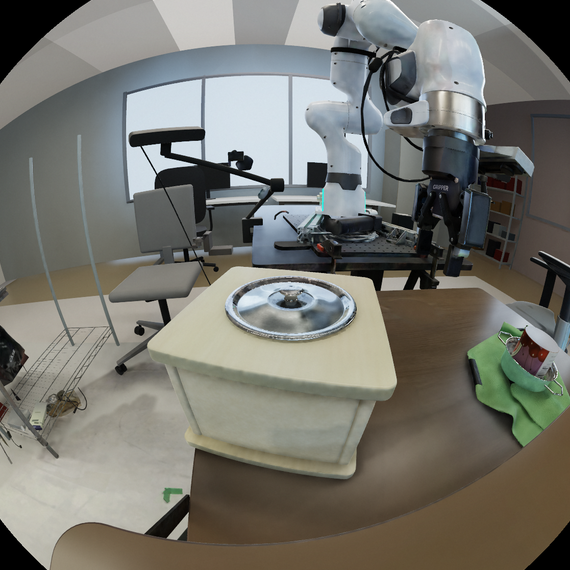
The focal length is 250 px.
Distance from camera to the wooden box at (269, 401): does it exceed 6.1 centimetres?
yes
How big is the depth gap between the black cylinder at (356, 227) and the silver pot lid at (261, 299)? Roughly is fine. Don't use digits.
forty-three centimetres
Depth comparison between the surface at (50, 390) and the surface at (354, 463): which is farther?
the surface at (50, 390)
